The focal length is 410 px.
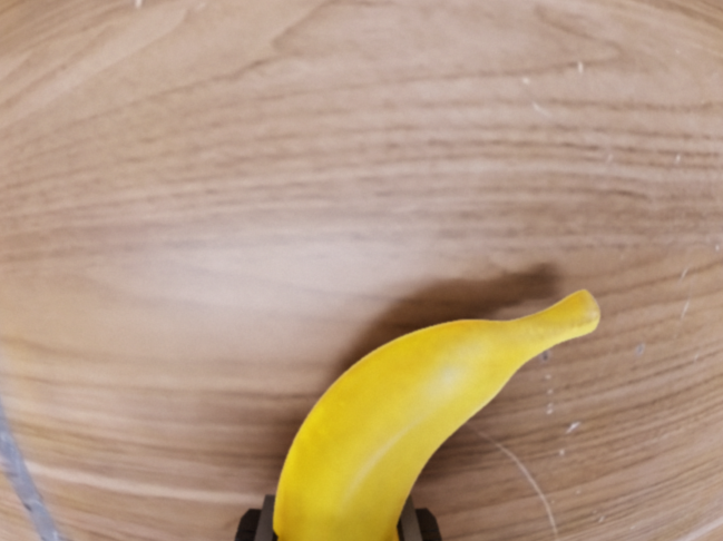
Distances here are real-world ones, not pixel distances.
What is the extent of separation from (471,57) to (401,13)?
0.080ft

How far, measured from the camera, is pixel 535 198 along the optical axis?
0.12 meters

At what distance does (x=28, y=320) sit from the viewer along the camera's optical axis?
0.384 feet

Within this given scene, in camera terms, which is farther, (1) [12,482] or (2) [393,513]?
(1) [12,482]

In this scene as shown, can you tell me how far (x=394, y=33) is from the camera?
106 mm

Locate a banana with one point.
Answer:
[431,379]

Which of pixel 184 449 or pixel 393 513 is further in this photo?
pixel 184 449

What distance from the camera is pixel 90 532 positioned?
0.463 ft

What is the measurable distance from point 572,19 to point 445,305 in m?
0.10

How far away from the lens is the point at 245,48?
104 mm

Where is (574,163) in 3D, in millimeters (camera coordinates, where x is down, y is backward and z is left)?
(-34, -117, -68)

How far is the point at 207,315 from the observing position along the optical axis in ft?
0.40

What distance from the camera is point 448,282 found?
0.404 ft

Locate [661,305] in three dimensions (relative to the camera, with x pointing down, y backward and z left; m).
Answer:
(0.013, -0.131, -0.116)

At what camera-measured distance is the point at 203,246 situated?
0.381ft

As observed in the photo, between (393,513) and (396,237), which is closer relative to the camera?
(393,513)

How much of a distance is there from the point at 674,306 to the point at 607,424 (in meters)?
0.05

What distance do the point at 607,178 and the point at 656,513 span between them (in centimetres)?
18.8
